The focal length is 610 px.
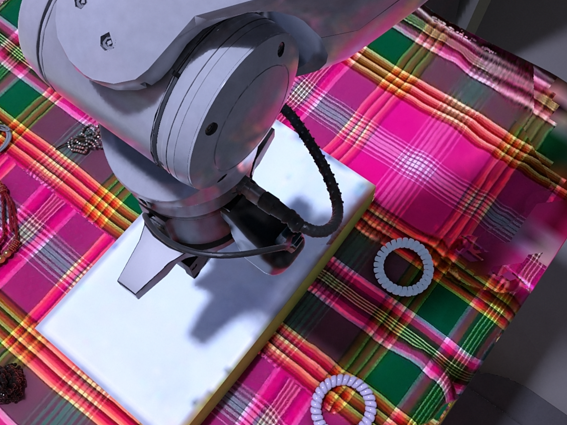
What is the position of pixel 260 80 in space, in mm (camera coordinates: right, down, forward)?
(-9, -52, 239)

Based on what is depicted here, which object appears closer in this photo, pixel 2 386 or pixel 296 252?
pixel 296 252

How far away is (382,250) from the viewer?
567 millimetres

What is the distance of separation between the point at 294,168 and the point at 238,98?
334 millimetres

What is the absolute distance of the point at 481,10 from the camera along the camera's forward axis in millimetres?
1141

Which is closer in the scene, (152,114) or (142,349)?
(152,114)

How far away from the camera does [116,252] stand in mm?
532

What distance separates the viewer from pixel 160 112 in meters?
0.229

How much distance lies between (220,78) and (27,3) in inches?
3.51

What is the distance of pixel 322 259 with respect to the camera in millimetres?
541

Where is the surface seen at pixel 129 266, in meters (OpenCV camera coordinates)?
(-0.099, 0.035, 0.392)

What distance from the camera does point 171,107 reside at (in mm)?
226

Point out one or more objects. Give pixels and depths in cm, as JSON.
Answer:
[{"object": "beaded hairpin", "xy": [85, 140], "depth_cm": 60.2}, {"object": "spiral hair tie", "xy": [368, 420], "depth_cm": 50.4}, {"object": "red cord bracelet", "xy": [3, 192], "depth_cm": 58.0}]

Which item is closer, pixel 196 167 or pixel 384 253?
pixel 196 167

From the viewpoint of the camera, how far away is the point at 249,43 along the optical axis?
0.744ft

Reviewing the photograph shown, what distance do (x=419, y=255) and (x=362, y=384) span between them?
0.131 metres

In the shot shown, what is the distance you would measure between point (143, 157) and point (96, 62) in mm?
101

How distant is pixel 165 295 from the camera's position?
1.699 feet
